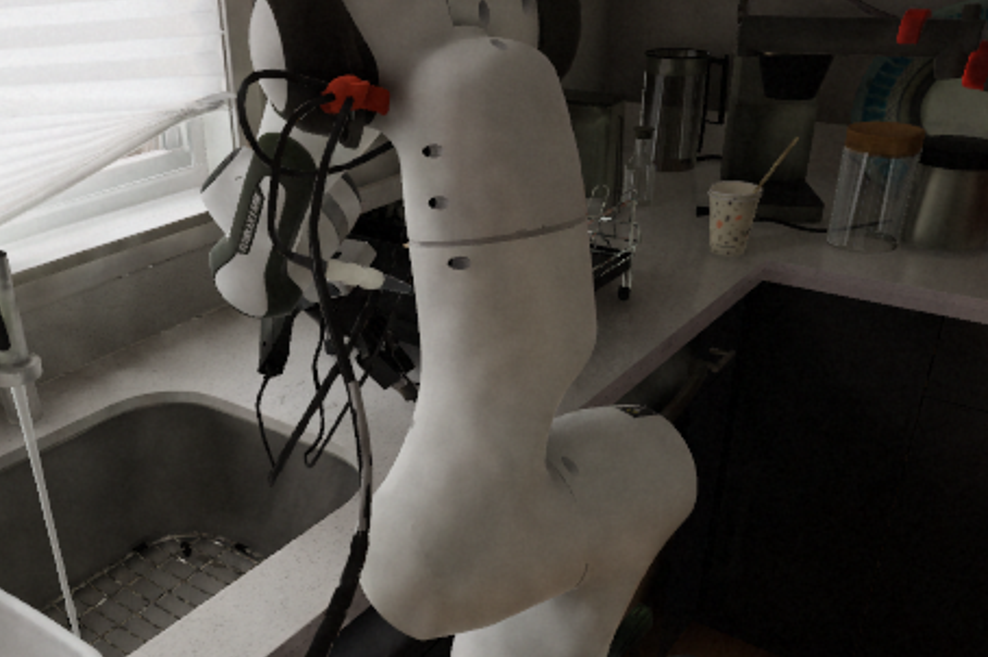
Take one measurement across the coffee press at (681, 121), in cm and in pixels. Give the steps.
True size ≈ 27.6 cm
Edge pixels: (678, 171), (687, 48)
Apparent size = √((687 − 678)² + (171 − 48)²) = 123 px
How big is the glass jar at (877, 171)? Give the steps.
True size ≈ 22.1 cm
Edge pixels: (862, 254), (887, 122)
Apparent size = √((887 − 862)² + (254 − 122)²) = 134 px
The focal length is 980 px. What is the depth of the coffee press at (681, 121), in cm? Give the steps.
Distance = focal length × true size ÷ apparent size = 980 × 27.6 ÷ 123 = 219.9 cm
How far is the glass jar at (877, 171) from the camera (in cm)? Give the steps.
Distance = focal length × true size ÷ apparent size = 980 × 22.1 ÷ 134 = 161.6 cm
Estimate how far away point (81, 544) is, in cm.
130.2
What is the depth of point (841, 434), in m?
1.770
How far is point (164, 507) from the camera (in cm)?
138.6
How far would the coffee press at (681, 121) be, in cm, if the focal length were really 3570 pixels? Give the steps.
Distance = focal length × true size ÷ apparent size = 3570 × 27.6 ÷ 123 = 801.1 cm
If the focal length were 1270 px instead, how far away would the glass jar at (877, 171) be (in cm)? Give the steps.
Distance = focal length × true size ÷ apparent size = 1270 × 22.1 ÷ 134 = 209.5 cm
